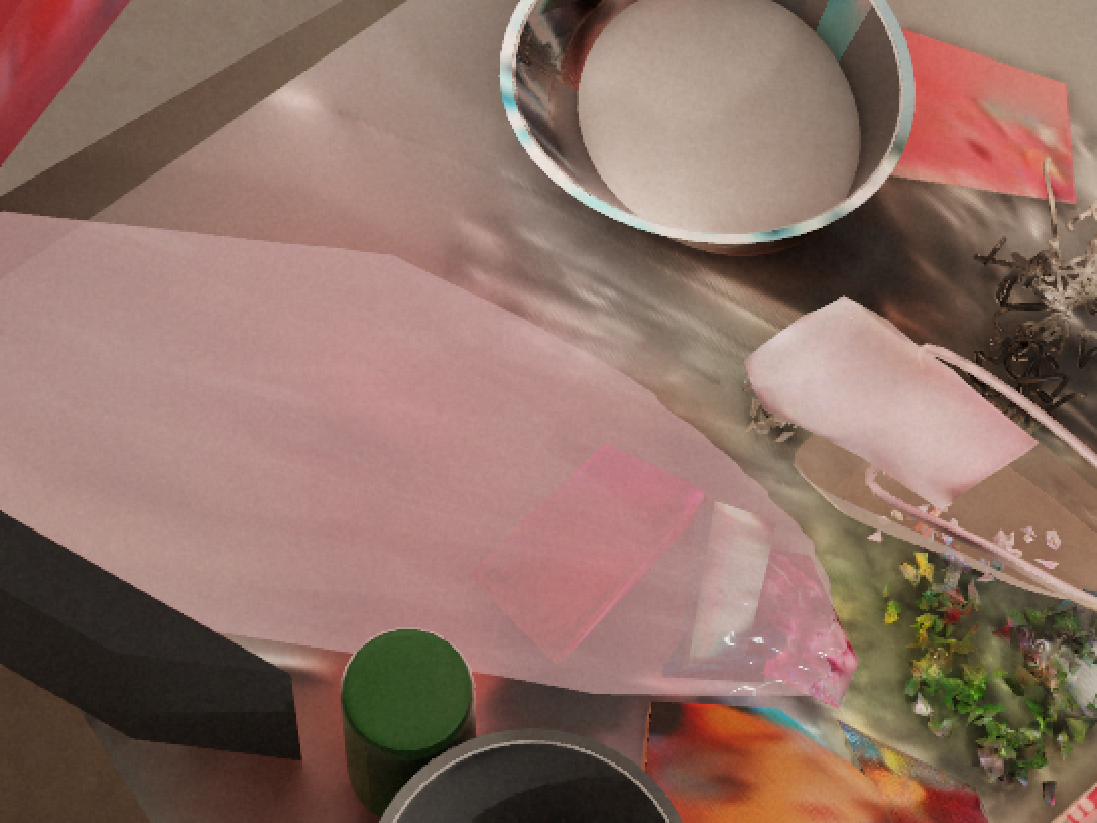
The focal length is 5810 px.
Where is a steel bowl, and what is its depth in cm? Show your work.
Position in the image: (767, 53)
Endpoints: (518, 4), (906, 143)
Span in the image = √((906 − 518)² + (143 − 4)²) = 412 px
Physical span ≈ 31.5 cm
Depth = focal length × physical span ÷ span in the image = 5810 × 31.5 ÷ 412 = 444.2 cm
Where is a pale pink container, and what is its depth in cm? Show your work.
Position in the image: (942, 458)
Endpoints: (932, 550), (1031, 401)
Span in the image = √((1031 − 932)² + (550 − 401)²) = 179 px
Physical span ≈ 13.7 cm
Depth = focal length × physical span ÷ span in the image = 5810 × 13.7 ÷ 179 = 444.7 cm
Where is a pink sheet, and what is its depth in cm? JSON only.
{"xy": [985, 134], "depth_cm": 448.8}
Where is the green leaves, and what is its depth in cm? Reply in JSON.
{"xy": [1047, 656], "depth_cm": 433.4}
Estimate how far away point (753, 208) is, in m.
4.460
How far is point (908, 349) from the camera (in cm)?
430.8
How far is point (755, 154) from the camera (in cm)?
447.5
